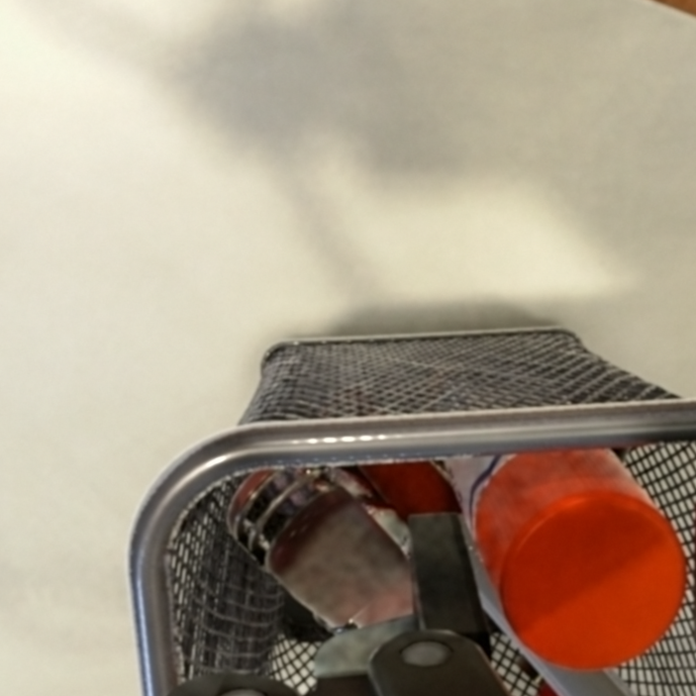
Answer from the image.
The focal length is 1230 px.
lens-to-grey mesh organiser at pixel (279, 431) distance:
156mm.
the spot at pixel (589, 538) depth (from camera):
163mm.
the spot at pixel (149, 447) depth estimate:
270mm.
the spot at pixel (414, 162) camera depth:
258mm.
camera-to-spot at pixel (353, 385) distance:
203mm.
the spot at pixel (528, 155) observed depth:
258mm.
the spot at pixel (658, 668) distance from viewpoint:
233mm.
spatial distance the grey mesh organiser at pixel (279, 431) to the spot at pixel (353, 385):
48mm.
